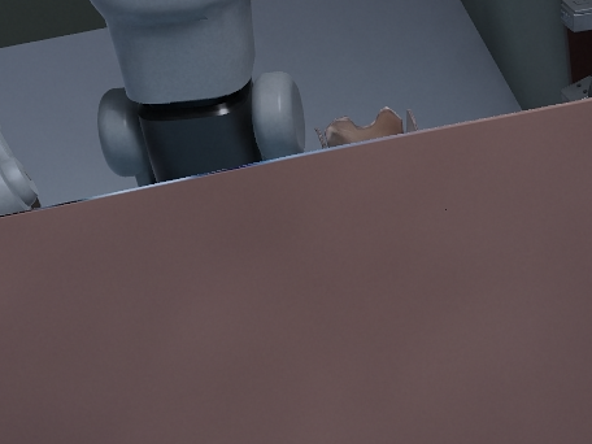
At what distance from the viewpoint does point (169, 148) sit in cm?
345.1

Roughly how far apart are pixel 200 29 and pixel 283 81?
7.02 inches

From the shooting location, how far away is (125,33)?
3.35 metres

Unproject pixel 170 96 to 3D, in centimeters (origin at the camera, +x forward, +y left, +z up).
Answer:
(338.9, 16.9, 16.9)

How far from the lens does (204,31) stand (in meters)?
3.33

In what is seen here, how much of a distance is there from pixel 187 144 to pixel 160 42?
0.17 meters

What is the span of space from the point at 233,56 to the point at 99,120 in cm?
22.9

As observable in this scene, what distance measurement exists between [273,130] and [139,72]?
0.671 ft

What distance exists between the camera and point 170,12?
3.30m

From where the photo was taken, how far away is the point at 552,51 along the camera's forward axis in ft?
14.85

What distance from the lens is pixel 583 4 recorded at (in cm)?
301.0

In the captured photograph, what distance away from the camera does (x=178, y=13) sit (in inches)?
129.91

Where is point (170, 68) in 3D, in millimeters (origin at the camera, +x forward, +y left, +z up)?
(3365, 168, 206)

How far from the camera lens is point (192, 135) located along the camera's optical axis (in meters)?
3.43

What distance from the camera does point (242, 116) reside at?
3.43m

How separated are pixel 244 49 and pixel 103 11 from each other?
20.1 centimetres

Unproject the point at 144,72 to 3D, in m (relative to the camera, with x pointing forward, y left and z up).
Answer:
(3.373, 0.203, 0.201)

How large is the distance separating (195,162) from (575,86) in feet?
2.05
